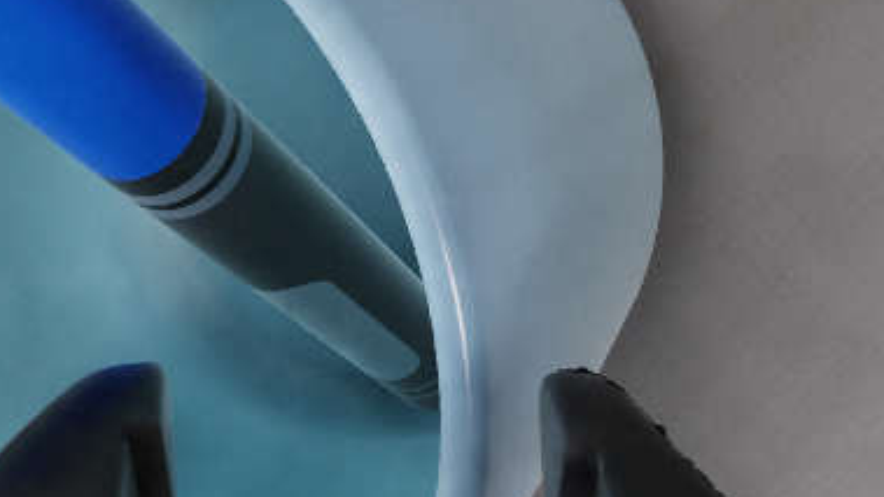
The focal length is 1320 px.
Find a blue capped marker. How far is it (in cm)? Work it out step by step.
Position in the image: (379, 320)
Edge pixels: (266, 300), (342, 205)
Span in pixels = √((342 − 266)² + (300 − 205)²) = 122 px
Physical span ≈ 1.4 cm
Distance from the camera = focal length × physical span / span in pixels = 1320 × 1.4 / 122 = 15.1 cm
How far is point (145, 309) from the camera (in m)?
0.211
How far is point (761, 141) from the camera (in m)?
0.186
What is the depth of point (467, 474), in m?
0.089
